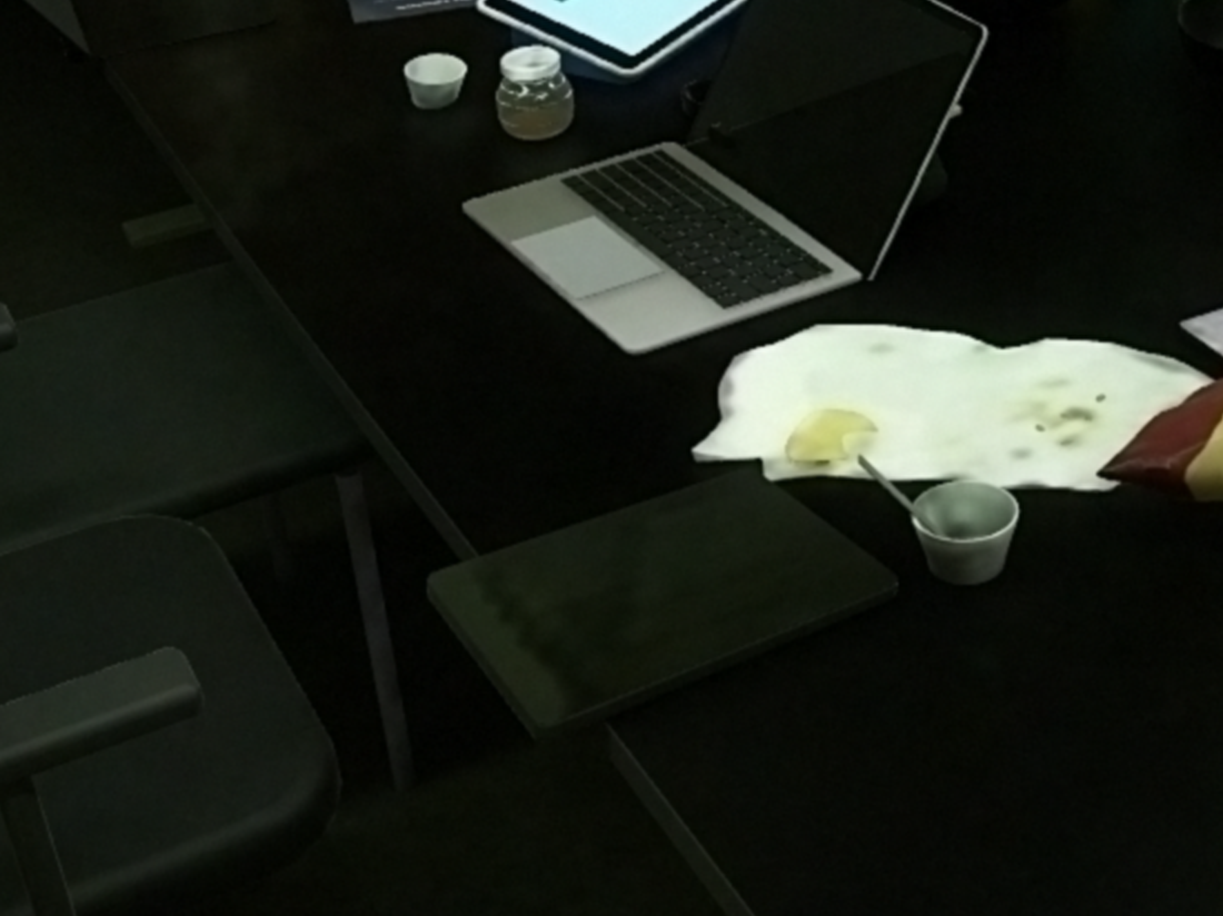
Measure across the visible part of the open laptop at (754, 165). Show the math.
Real size ≈ 36.9 cm
Edge pixels: (583, 315), (940, 4)
Size in pixels = √((940 - 583)² + (315 - 4)²) = 473 px
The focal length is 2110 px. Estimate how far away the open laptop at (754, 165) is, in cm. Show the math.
Depth = focal length × real size / size in pixels = 2110 × 36.9 / 473 = 164.6 cm
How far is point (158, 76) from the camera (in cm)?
212.1
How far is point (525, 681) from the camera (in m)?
1.246
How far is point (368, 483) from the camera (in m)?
2.784
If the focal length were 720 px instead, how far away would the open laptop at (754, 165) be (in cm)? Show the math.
Depth = focal length × real size / size in pixels = 720 × 36.9 / 473 = 56.2 cm
